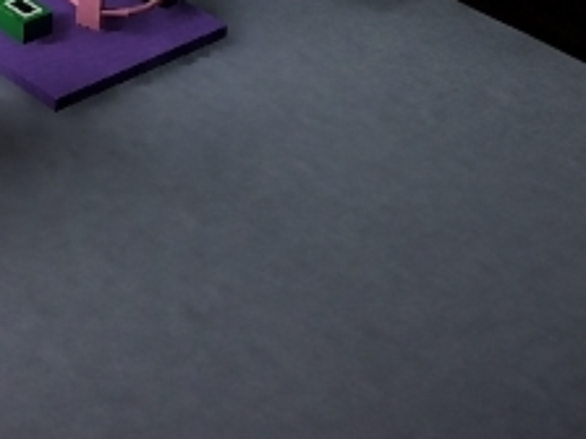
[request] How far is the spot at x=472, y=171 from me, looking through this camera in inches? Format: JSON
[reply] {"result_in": 28.2}
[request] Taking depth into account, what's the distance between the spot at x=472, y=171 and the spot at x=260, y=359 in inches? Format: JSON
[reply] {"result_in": 7.2}
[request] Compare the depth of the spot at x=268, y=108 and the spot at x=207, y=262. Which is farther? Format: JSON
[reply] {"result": "spot at x=268, y=108"}
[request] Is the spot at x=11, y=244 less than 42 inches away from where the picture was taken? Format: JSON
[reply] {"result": true}
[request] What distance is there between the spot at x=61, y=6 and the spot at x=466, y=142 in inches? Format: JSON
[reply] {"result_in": 9.3}
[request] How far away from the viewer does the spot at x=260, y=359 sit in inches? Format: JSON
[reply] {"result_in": 23.3}
